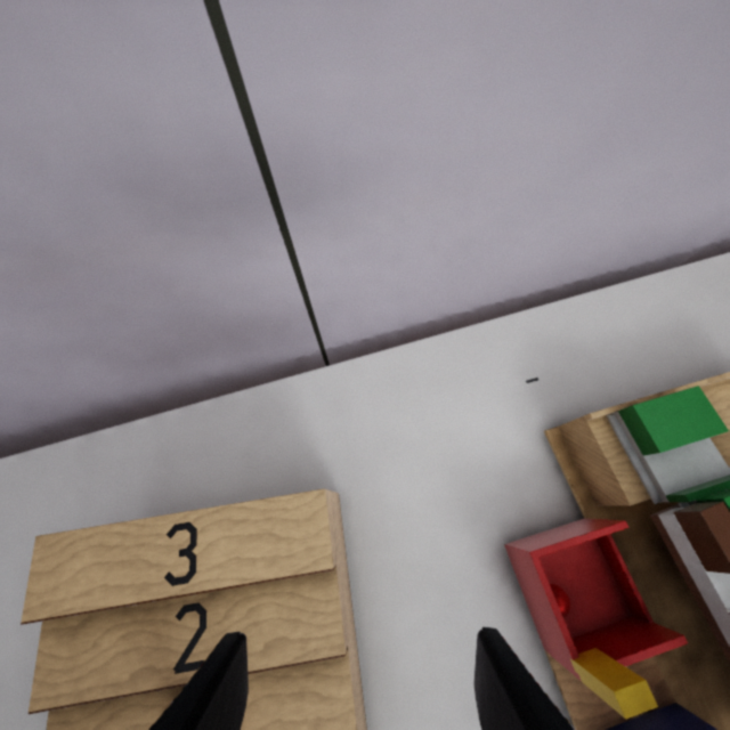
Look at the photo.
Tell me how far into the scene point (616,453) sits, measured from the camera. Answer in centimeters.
22.9 centimeters
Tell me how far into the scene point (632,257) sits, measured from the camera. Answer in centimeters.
33.9 centimeters
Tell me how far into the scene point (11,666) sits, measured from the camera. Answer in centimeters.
22.8 centimeters
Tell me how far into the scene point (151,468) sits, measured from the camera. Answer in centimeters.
27.2 centimeters
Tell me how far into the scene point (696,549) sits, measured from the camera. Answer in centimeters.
18.3 centimeters
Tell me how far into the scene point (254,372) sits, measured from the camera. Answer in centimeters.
33.3 centimeters
